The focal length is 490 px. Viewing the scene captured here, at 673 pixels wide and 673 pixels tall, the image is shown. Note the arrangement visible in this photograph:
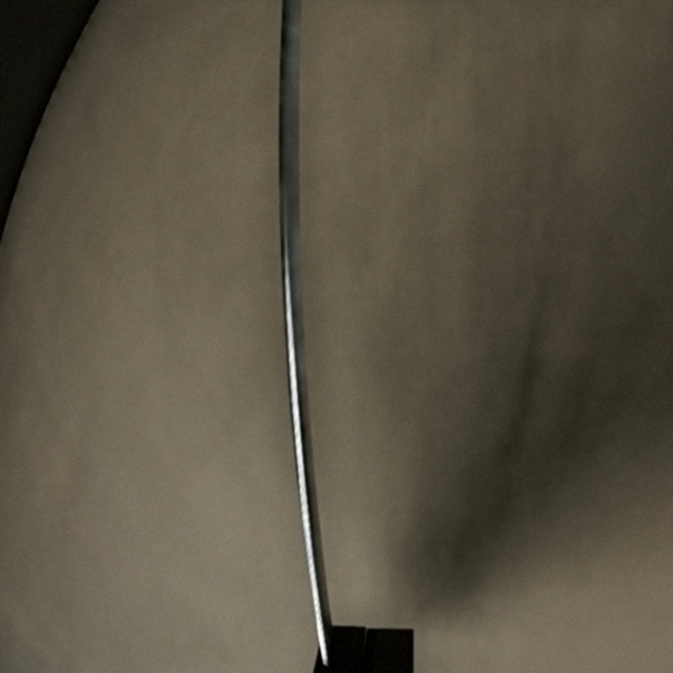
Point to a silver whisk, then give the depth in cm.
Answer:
(290,236), 4.4 cm

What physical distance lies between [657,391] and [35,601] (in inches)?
5.90

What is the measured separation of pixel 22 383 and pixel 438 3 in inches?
4.42

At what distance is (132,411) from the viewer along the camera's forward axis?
0.09 meters

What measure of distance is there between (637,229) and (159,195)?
3.35 inches

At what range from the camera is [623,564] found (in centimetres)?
7.6

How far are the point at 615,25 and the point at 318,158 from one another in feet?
0.20

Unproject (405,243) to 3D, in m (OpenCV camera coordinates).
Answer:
(0.011, -0.015, 0.077)

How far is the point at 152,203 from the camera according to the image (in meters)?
0.08

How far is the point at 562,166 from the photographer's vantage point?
0.07 m

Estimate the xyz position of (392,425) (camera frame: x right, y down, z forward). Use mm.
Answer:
(9, 15, 80)

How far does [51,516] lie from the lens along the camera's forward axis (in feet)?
0.30

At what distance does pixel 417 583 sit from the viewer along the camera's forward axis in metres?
0.08

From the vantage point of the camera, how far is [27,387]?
91 mm

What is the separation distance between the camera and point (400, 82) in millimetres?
75
